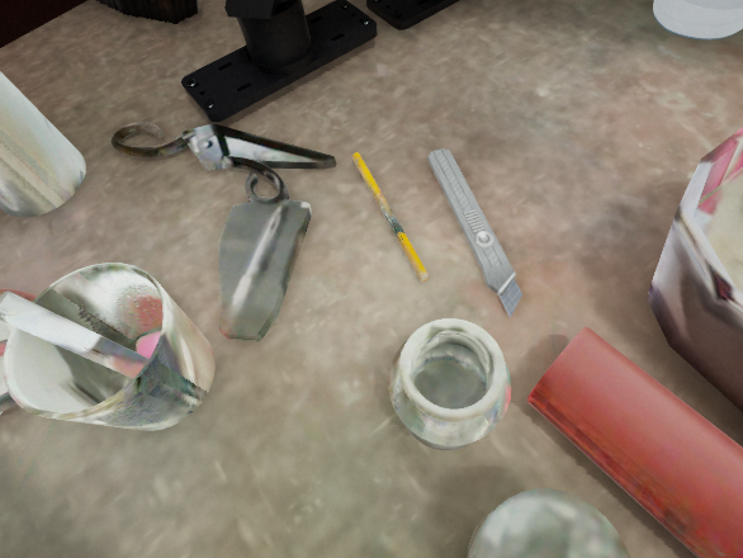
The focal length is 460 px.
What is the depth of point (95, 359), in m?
0.271
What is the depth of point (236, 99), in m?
0.430
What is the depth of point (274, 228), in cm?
36.3
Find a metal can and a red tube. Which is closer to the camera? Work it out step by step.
Metal can: pixel (37, 165), depth ≈ 37.5 cm
Red tube: pixel (696, 457), depth ≈ 22.6 cm
Depths: 22.6 < 37.5
Closer: red tube
